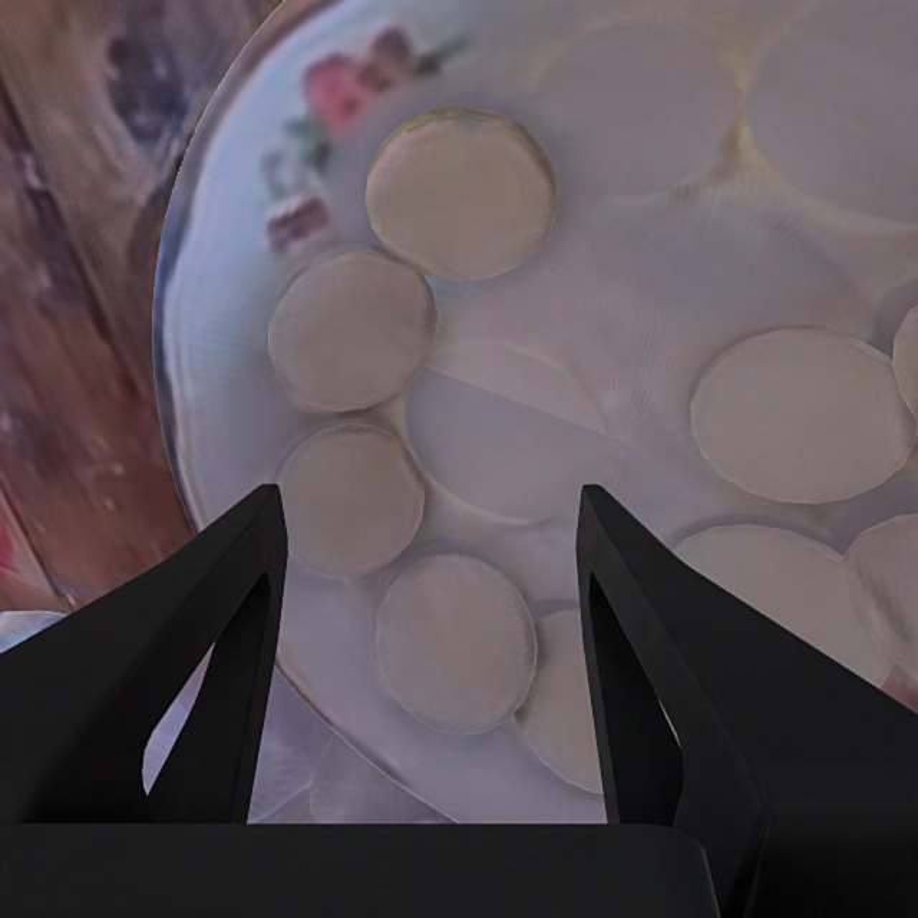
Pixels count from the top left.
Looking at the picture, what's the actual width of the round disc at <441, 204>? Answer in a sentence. The breadth of the round disc at <441, 204> is about 38 millimetres.
